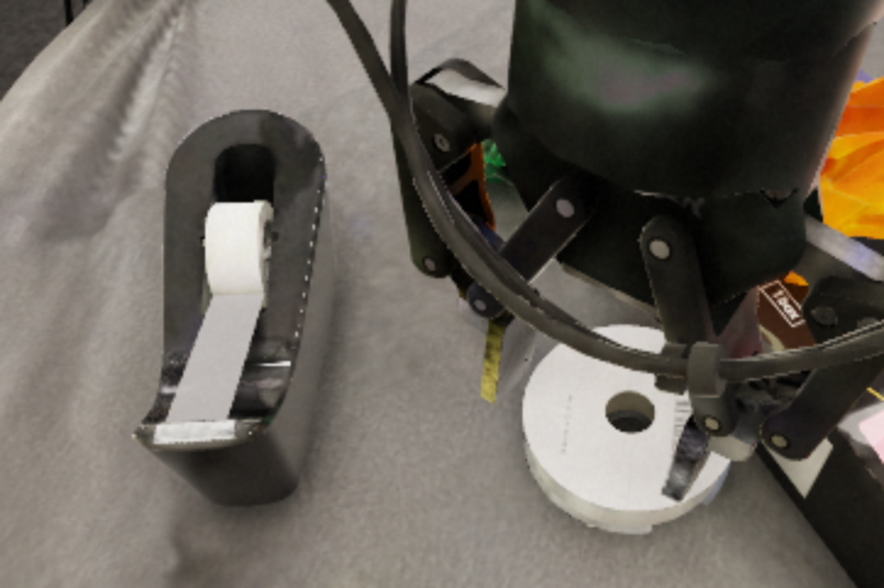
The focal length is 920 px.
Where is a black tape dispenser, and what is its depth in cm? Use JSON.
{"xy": [235, 430], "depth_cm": 29.2}
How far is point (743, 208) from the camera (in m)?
0.20
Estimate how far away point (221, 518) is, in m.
0.35
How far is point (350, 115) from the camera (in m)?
0.48
